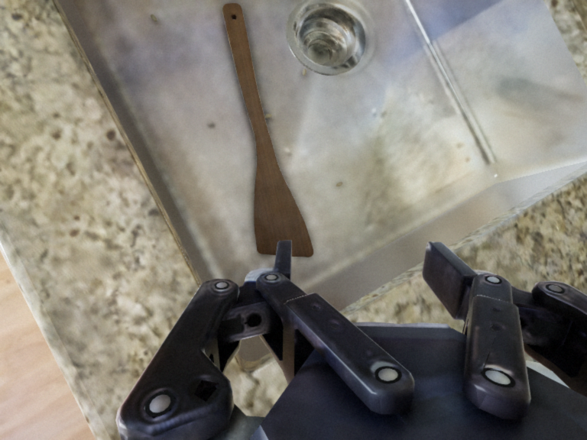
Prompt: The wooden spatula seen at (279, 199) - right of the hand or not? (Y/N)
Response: N

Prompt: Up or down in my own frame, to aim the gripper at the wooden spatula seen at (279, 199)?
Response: down

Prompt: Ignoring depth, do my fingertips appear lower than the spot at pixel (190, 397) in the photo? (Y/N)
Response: N

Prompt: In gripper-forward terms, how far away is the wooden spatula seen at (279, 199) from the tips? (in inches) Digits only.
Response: 8.2

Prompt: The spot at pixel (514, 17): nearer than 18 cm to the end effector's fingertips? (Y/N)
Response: N

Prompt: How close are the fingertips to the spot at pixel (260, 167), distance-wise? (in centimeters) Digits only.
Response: 23.3

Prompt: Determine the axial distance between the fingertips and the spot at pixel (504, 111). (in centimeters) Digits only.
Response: 25.9

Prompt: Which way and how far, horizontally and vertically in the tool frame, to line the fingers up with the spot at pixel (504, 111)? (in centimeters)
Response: right 23.2, up 7.1

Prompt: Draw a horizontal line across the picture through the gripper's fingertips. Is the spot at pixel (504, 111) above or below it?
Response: above

